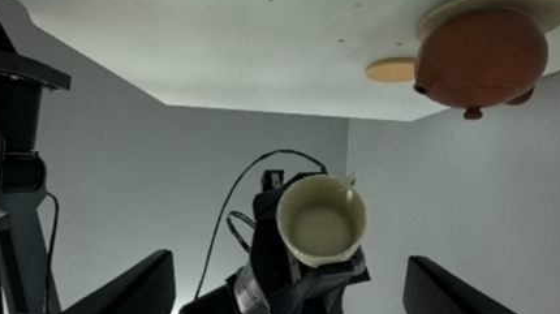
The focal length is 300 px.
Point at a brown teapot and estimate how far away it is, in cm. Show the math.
Pixel: (474, 35)
Endpoints: (479, 85), (484, 6)
Size in pixels = √((484 − 479)² + (85 − 6)²) = 79 px
True size ≈ 5.7 cm
Distance from the camera = focal length × true size / size in pixels = 300 × 5.7 / 79 = 21.6 cm
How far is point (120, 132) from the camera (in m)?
1.260
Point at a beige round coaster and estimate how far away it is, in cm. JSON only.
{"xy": [555, 1], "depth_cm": 20.6}
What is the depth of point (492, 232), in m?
0.439
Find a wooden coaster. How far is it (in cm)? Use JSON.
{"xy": [403, 67], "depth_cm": 34.8}
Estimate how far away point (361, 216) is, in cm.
18.9
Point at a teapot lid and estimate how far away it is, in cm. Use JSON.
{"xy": [466, 98], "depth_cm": 22.6}
